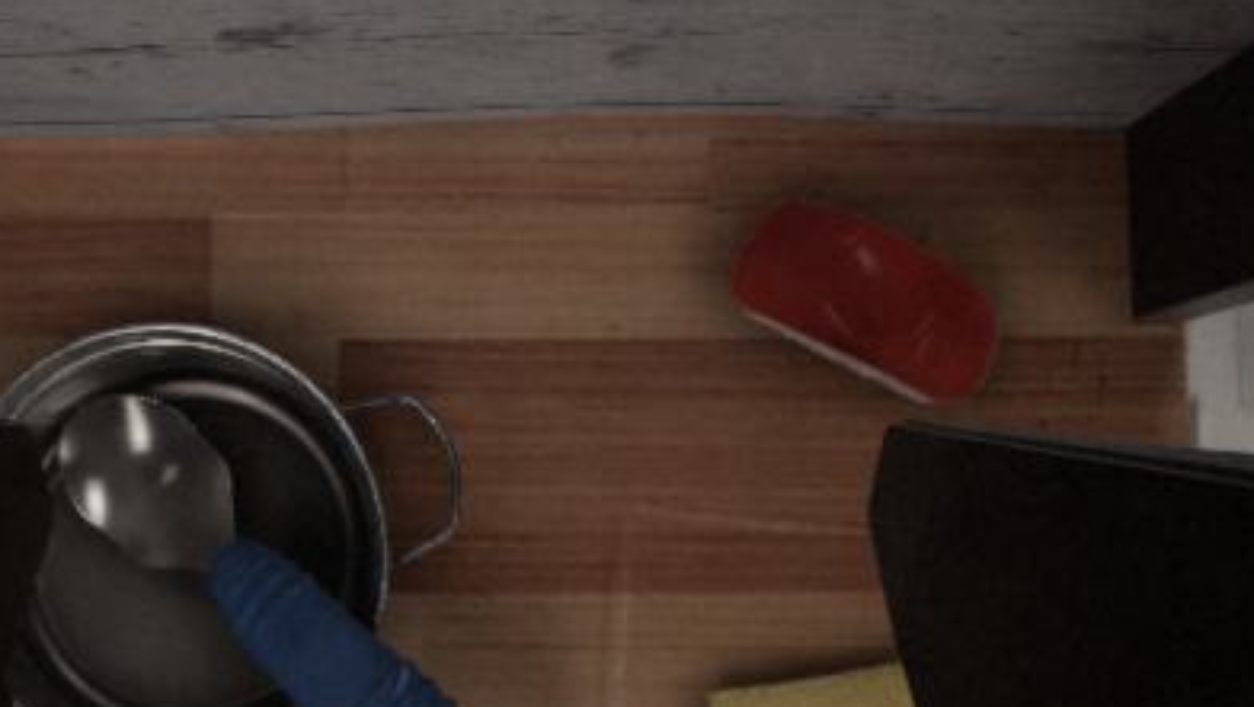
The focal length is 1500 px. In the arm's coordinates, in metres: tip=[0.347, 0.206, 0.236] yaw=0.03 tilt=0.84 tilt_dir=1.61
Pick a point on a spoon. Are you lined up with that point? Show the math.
Spoon: pixel (369, 695)
Spot straight below the gripper: (510, 492)
Offset right in the image ~ -0.028 m
Offset up in the image ~ -0.042 m
Image right, in the arm's axes = (cos(yaw), sin(yaw)) = (cos(0.03), sin(0.03)) = (1.000, 0.030)
Image up, in the arm's axes = (-sin(yaw), cos(yaw)) = (-0.030, 1.000)
Move = offset right * image right + offset up * image up = -0.028 * (1.000, 0.030) + (-0.042) * (-0.030, 1.000) = (-0.027, -0.043) m
Goal = tip + move = (0.347, 0.206) + (-0.027, -0.043) = (0.320, 0.163) m
Length of the move = sqrt((-0.027)**2 + (-0.043)**2) = 0.051 m
Lined up (within 0.02 m)? 0.051 >= 0.02, so no
